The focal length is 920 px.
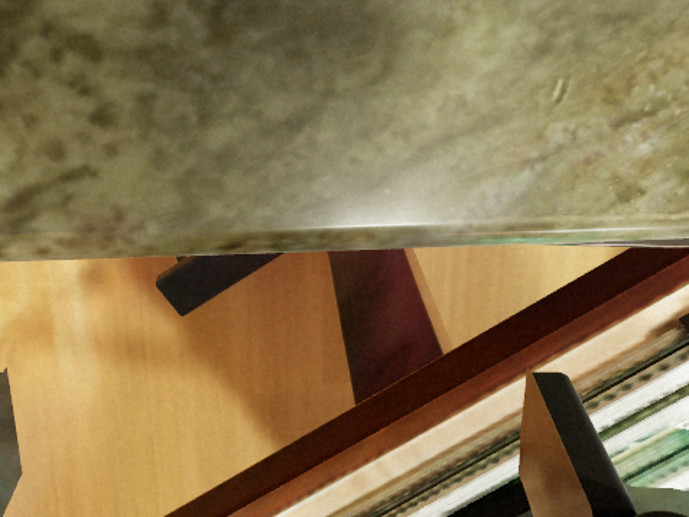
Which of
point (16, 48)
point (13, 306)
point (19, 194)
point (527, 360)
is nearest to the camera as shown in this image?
point (16, 48)

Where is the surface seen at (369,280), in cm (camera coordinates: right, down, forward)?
(2.4, 2.2, 89.1)

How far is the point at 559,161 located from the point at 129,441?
1264 millimetres

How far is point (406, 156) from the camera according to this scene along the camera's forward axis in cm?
39.3

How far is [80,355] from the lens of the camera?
1.45 metres

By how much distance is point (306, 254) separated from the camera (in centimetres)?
141.2

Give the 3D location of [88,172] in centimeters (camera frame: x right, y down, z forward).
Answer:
(-10.9, -3.6, 38.5)

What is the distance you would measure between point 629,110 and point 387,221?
0.11 metres

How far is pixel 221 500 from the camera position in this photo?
0.71 metres

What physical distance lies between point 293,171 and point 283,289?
1047mm

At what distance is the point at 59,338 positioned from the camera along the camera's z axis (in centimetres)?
143.8

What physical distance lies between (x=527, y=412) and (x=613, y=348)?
48.1 cm

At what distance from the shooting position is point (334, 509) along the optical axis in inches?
25.58

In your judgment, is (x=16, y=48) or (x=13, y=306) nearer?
(x=16, y=48)

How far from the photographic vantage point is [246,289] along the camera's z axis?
4.685ft

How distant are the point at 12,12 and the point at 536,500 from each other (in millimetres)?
296

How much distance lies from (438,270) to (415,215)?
1.04 metres

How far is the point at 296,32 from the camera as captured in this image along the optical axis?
36.8 centimetres

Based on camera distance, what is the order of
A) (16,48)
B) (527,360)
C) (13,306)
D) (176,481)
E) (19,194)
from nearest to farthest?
(16,48) → (19,194) → (527,360) → (13,306) → (176,481)

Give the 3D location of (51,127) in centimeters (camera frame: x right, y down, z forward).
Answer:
(-12.2, -5.4, 37.6)

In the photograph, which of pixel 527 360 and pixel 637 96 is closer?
pixel 637 96

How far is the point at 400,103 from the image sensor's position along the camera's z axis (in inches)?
15.09

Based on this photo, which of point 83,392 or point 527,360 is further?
point 83,392
